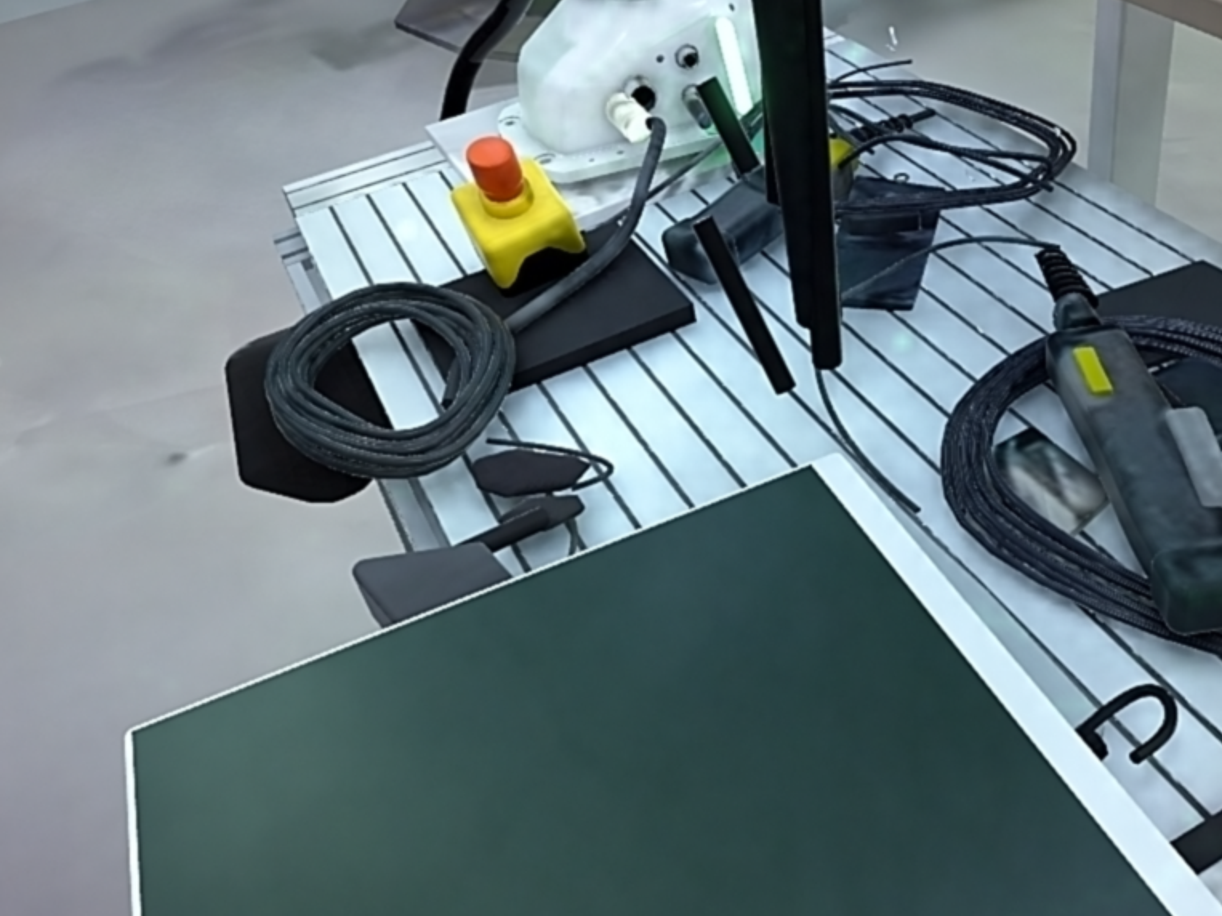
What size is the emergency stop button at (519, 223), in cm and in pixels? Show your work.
Actual size ~ 9.9 cm
Edge pixels: (477, 139), (548, 281)
Apparent size = sqrt((548 - 477)**2 + (281 - 139)**2) = 159 px
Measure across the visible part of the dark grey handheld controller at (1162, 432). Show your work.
Actual size ~ 5.6 cm
Edge pixels: (1094, 465), (1204, 412)
Apparent size = sqrt((1204 - 1094)**2 + (465 - 412)**2) = 122 px
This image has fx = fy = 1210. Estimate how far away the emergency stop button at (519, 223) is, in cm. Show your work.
Distance = focal length * actual size / apparent size = 1210 * 9.9 / 159 = 75.3 cm
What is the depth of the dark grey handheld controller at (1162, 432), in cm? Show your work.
Distance = focal length * actual size / apparent size = 1210 * 5.6 / 122 = 55.5 cm
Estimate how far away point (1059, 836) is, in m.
0.407
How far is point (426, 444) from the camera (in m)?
0.649
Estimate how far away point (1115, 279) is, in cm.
74.0
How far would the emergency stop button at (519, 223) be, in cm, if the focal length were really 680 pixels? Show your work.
Distance = focal length * actual size / apparent size = 680 * 9.9 / 159 = 42.3 cm
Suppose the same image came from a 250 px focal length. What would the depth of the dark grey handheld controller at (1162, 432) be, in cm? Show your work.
Distance = focal length * actual size / apparent size = 250 * 5.6 / 122 = 11.5 cm
